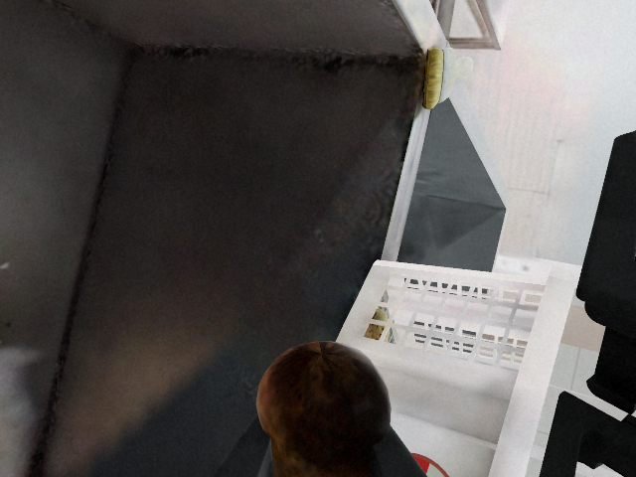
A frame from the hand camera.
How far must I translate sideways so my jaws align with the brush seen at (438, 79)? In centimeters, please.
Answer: Just about 11.2 cm to the right.
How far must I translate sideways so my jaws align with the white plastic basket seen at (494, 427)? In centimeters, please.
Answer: Just about 12.2 cm to the right.
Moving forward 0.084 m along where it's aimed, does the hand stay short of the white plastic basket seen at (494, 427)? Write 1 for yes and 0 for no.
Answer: 1
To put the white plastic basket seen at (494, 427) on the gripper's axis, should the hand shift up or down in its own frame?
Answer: It's down in the gripper's frame.
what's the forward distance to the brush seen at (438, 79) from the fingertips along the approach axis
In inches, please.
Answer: Around 15.5 in forward.
